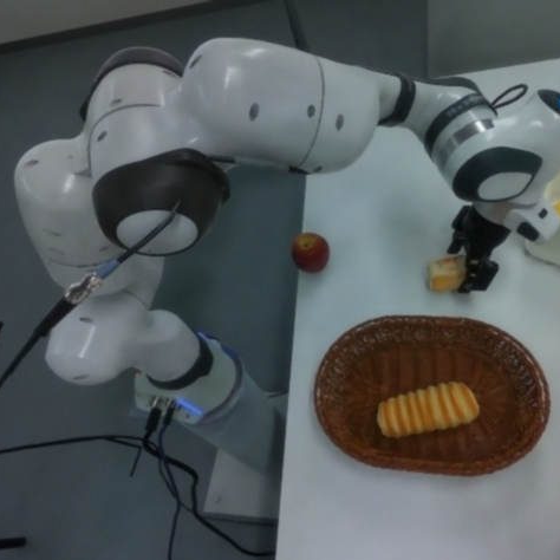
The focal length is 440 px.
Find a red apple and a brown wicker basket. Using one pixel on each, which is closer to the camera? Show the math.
Red apple: at (316, 249), depth ≈ 85.3 cm
Brown wicker basket: at (415, 363), depth ≈ 75.8 cm
Comparison: 75.8 < 85.3
Answer: brown wicker basket
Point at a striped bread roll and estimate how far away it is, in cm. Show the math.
Position in the image: (461, 409)
Edge pixels: (379, 424), (474, 397)
Size in the image = √((474 − 379)² + (424 − 397)²) = 99 px
Physical size ≈ 15.0 cm
Depth = focal length × physical size / size in the image = 440 × 15.0 / 99 = 66.7 cm
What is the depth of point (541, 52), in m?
1.703
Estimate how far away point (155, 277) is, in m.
0.681
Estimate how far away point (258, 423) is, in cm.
108.2
